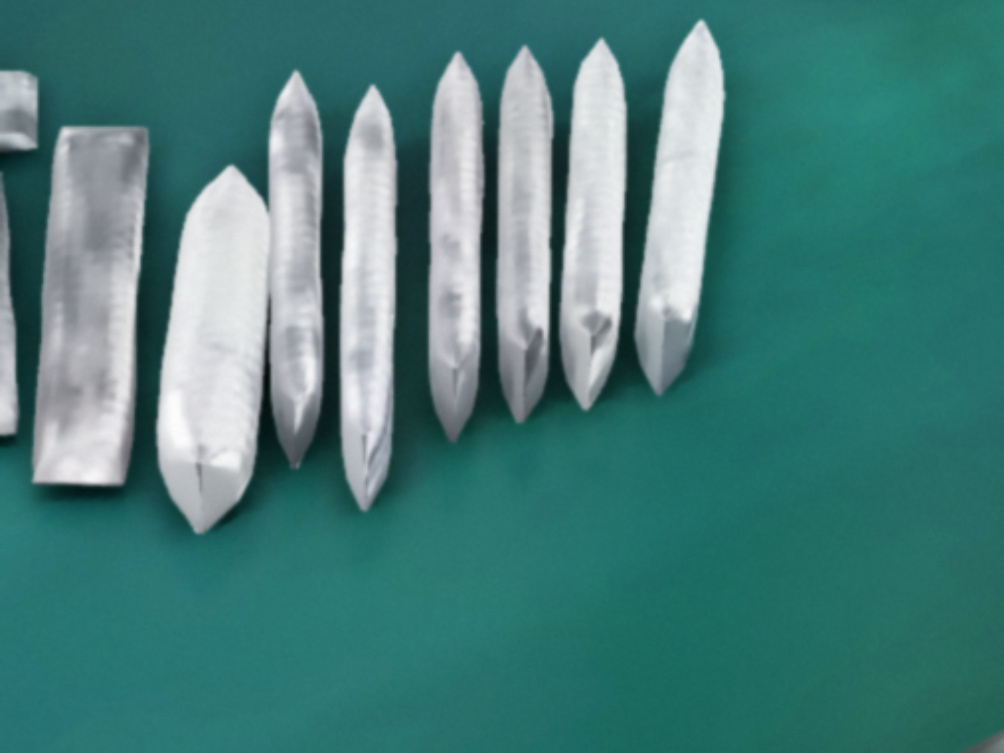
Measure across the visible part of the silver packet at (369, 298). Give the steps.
Physical size ≈ 1.1 cm
Opposite edges: (342, 297), (394, 299)
Size in the image = √((394 − 342)² + (299 − 297)²) = 52 px
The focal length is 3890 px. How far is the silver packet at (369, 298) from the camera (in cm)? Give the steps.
Distance = focal length × physical size ÷ size in the image = 3890 × 1.1 ÷ 52 = 82.3 cm
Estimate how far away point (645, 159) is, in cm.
89.8
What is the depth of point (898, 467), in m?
0.843
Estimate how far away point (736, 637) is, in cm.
81.1
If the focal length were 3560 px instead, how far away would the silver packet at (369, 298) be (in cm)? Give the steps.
Distance = focal length × physical size ÷ size in the image = 3560 × 1.1 ÷ 52 = 75.3 cm
